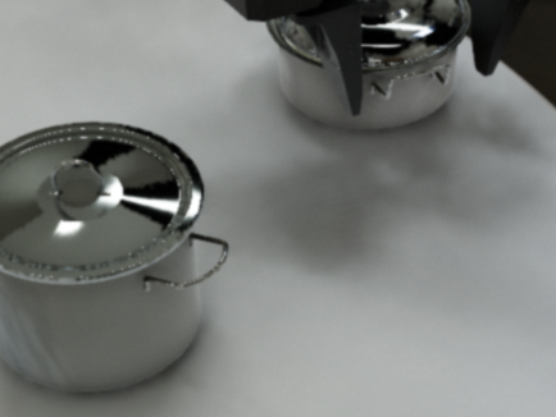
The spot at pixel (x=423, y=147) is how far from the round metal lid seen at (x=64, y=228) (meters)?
Approximately 0.216 m.

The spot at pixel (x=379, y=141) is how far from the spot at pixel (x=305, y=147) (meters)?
Approximately 0.036 m.

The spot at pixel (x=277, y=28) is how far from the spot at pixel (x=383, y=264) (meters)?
Approximately 0.147 m.

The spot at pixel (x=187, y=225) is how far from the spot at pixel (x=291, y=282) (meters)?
Approximately 0.089 m.

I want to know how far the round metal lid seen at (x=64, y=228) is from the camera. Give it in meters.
Close to 0.700 m.

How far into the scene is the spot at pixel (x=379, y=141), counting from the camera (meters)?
0.851 m, roughly.

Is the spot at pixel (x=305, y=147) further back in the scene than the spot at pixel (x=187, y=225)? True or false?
True

